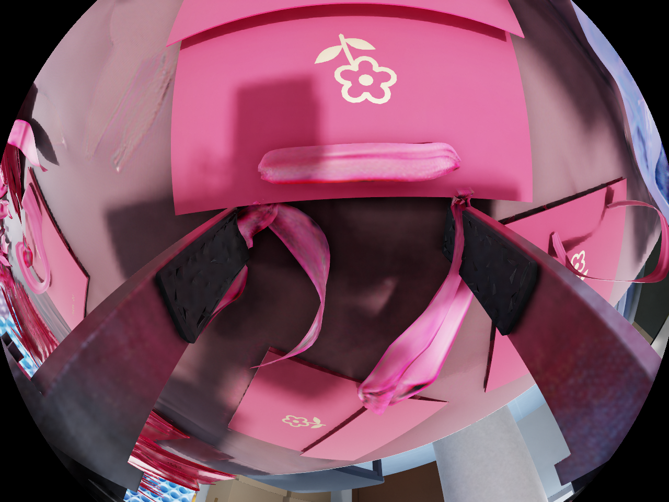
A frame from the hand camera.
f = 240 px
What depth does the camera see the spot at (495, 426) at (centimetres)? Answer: 23.8 cm
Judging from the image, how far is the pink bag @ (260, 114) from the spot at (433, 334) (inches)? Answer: 4.3 in
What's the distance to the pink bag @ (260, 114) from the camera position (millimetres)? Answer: 67 mm
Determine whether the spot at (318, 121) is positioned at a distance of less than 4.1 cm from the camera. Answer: nope
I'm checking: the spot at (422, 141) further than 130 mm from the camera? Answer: nope
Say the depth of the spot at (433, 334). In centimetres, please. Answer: 9.2 cm
